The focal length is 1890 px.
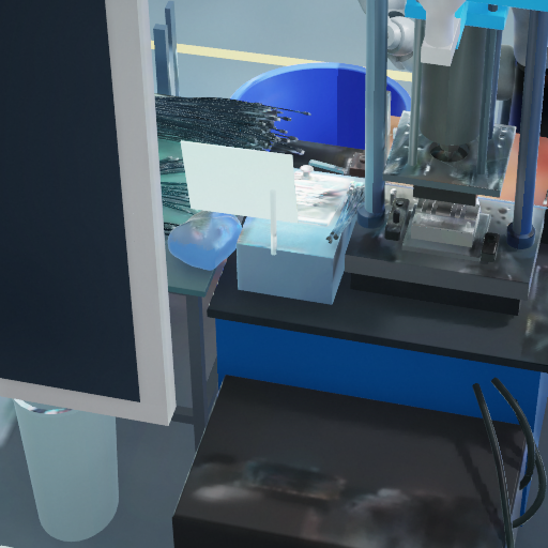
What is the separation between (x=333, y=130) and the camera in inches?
217.85

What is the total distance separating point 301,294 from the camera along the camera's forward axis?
4.435 m

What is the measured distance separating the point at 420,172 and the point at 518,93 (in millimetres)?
669

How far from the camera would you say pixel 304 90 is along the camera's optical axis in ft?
17.826

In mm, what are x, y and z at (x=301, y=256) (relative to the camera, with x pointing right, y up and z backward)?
(63, 41, -4351)

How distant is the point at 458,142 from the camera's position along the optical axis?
13.724ft

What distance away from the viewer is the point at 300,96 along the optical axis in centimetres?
544.6

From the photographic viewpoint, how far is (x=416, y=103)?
4125mm

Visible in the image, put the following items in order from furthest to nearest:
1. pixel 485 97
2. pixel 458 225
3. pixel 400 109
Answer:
pixel 400 109
pixel 458 225
pixel 485 97

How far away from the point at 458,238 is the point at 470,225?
4.2 cm

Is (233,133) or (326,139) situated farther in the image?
(326,139)

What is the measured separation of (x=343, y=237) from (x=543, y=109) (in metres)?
0.723

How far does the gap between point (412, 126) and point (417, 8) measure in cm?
32.4

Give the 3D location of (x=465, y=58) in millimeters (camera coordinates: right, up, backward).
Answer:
(408, 460, -4027)

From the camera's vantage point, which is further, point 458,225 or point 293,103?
point 293,103

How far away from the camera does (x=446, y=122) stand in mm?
4145

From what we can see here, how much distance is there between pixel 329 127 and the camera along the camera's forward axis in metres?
5.530

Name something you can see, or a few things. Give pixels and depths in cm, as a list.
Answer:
- injection press [440,147]: 432.5 cm
